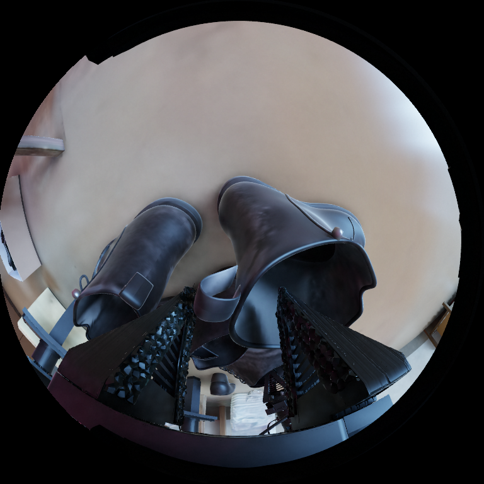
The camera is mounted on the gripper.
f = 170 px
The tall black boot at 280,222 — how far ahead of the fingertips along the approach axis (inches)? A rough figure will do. 1
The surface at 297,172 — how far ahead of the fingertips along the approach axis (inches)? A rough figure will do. 6
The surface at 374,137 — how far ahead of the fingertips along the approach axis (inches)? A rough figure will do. 6
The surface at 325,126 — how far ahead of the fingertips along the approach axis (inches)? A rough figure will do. 6
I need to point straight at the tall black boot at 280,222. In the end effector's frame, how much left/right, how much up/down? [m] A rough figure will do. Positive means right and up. [+0.03, +0.04]
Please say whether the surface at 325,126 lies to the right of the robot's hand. Yes.
